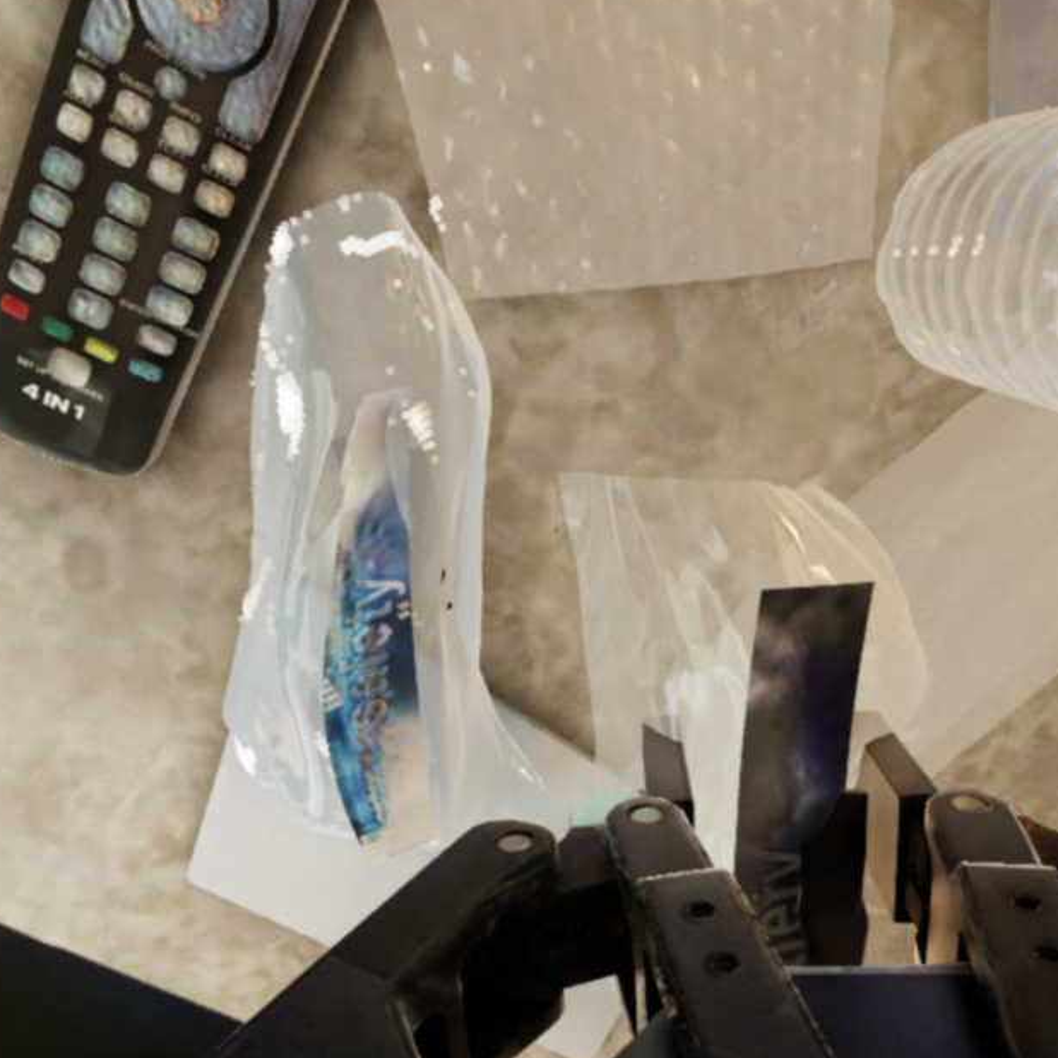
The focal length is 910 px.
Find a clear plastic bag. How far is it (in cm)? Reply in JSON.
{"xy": [413, 767], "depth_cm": 22.8}
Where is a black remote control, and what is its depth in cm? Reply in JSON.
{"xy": [105, 228], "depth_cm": 19.7}
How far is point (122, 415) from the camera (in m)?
0.214
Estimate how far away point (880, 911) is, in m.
0.351
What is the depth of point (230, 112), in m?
0.194
